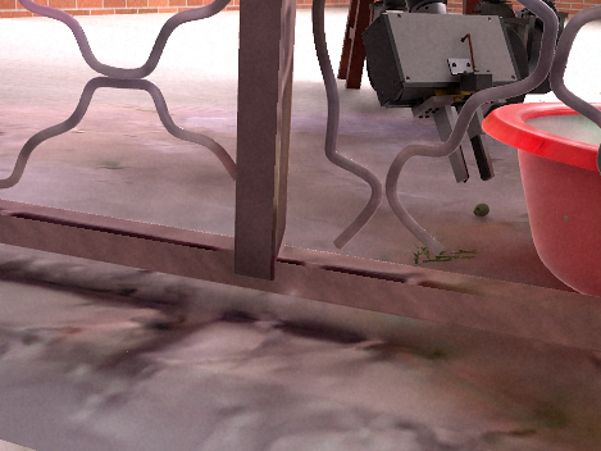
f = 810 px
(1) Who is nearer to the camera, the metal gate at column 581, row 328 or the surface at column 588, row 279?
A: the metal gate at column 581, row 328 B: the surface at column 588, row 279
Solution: A
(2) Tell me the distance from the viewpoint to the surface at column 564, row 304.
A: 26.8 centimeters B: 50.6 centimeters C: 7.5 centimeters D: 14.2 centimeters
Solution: B
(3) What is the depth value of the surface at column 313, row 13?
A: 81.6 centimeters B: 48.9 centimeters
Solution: B
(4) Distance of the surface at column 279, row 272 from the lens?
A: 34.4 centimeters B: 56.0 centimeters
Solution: B
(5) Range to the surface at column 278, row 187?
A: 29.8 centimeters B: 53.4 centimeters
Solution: B
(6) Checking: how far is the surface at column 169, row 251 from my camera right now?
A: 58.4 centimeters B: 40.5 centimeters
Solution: A
